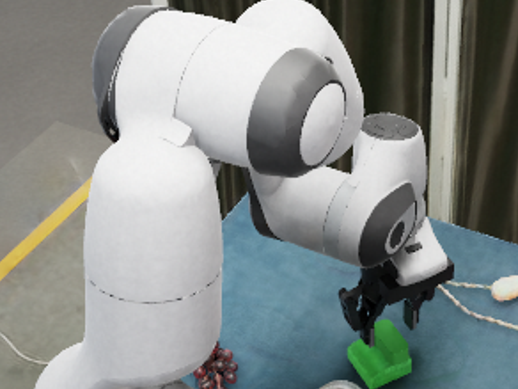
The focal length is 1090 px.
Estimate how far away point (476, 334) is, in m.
1.503
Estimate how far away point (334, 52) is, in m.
0.956
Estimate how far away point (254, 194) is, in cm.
121.3
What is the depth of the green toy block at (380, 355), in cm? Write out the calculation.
Actual size ~ 7.7 cm
Opposite edges: (357, 371), (405, 339)
Size in pixels = sqrt((405 - 357)**2 + (371 - 339)**2) = 58 px
Depth = focal length * actual size / size in pixels = 1090 * 7.7 / 58 = 144.7 cm
